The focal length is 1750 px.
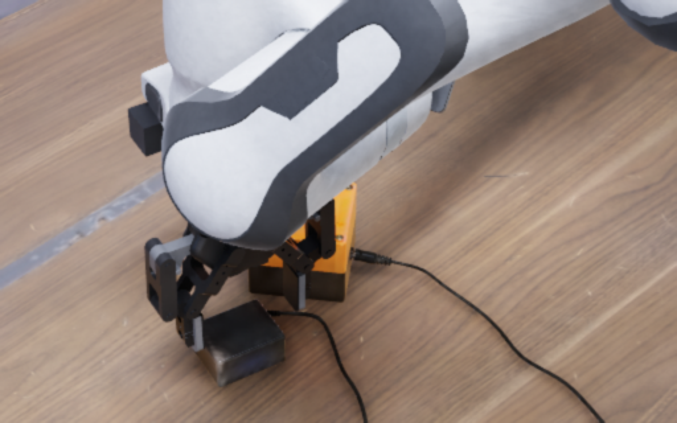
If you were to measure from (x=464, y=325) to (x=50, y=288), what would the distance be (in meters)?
0.325

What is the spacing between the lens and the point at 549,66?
5.198 feet

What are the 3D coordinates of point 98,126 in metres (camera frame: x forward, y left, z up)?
(1.516, 0.208, 0.074)

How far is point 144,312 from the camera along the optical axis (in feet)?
4.446

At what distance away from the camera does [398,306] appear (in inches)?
53.69

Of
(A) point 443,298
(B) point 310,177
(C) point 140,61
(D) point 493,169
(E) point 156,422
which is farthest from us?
(C) point 140,61

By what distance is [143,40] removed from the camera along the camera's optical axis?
1.605 m

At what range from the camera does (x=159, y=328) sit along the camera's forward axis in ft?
4.407

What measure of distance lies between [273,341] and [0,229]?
0.886 feet

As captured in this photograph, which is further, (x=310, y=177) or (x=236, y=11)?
(x=236, y=11)

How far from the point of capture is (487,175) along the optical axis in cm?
147.6

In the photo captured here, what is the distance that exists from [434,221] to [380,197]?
52mm

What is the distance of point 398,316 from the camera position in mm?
1356

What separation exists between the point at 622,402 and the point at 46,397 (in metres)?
0.424

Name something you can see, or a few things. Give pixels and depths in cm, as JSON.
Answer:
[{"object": "black block", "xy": [246, 331], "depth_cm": 130.3}]

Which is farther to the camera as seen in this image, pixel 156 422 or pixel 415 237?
pixel 415 237

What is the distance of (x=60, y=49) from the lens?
1594 mm

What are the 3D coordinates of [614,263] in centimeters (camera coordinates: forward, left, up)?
(140.1, -22.0, -4.2)
